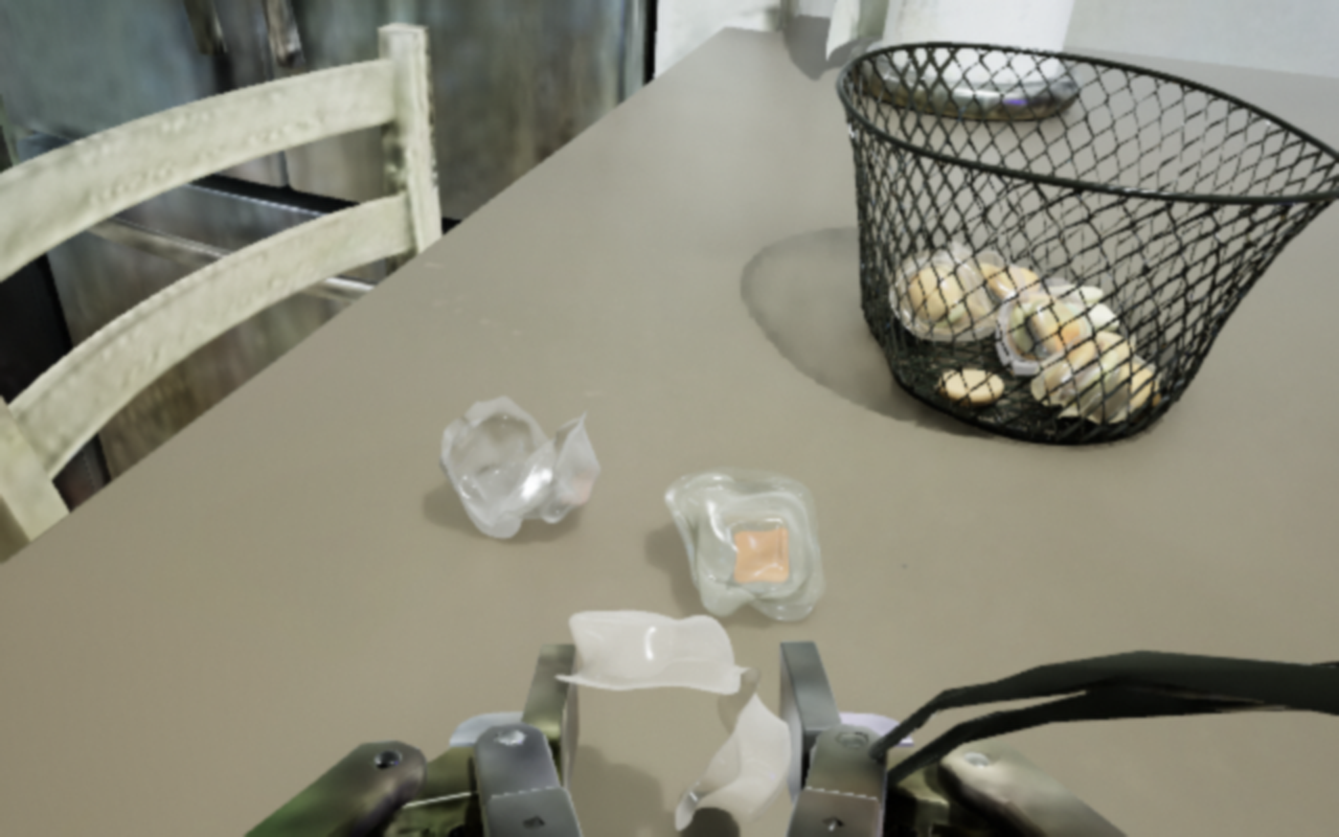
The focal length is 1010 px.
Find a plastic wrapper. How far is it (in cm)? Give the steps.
Position in the image: (760, 517)
Opposite edges: (735, 467), (755, 608)
Size in the image = √((755 − 735)² + (608 − 467)²) = 142 px
Actual size ≈ 4.3 cm
Distance from the camera = focal length × actual size / size in the image = 1010 × 4.3 / 142 = 30.6 cm
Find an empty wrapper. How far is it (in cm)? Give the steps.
Position in the image: (490, 467)
Opposite edges: (448, 480), (589, 445)
Size in the image = √((589 − 448)² + (480 − 445)²) = 145 px
Actual size ≈ 4.5 cm
Distance from the camera = focal length × actual size / size in the image = 1010 × 4.5 / 145 = 31.3 cm
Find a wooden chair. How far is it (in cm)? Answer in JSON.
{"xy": [291, 262], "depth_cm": 71.5}
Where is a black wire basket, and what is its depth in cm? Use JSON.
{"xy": [1116, 430], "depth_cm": 38.4}
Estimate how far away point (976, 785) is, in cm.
15.2
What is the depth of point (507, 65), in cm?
100.9
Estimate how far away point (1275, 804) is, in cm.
25.4
